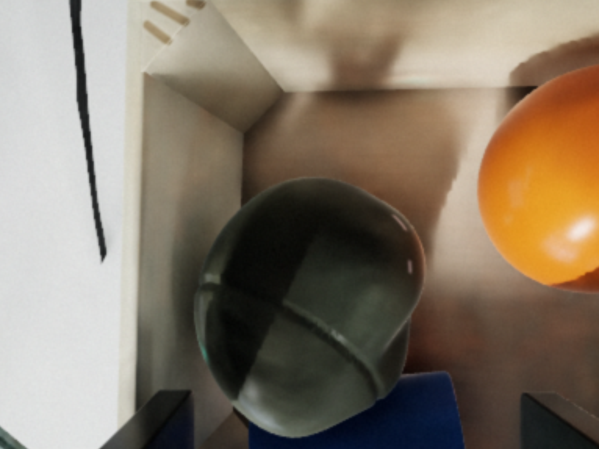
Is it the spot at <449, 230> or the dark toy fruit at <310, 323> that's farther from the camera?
Out of the spot at <449, 230> and the dark toy fruit at <310, 323>, the one further from the camera is the spot at <449, 230>.
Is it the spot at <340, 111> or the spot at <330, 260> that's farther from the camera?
Out of the spot at <340, 111> and the spot at <330, 260>, the one further from the camera is the spot at <340, 111>.
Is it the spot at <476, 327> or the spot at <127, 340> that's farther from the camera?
Out of the spot at <476, 327> and the spot at <127, 340>, the one further from the camera is the spot at <476, 327>.
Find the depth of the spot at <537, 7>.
The spot at <537, 7> sits 0.086 meters from the camera.
